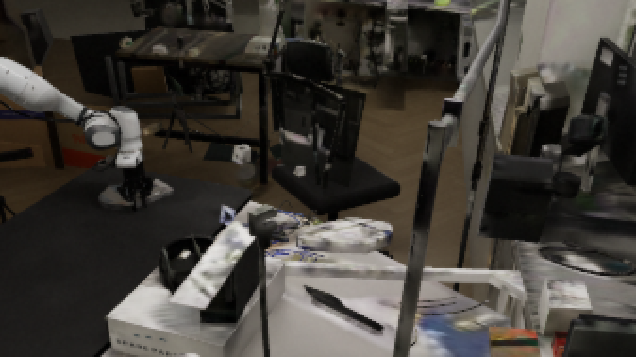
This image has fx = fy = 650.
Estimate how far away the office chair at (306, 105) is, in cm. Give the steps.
True size ≈ 76.1 cm
Edge pixels: (285, 47), (346, 209)
Apparent size = √((346 - 285)² + (209 - 47)²) = 173 px
Distance = focal length · true size / apparent size = 650 · 76.1 / 173 = 285.9 cm
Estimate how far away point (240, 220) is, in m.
2.317
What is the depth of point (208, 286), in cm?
148.4
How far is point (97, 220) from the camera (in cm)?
223.7
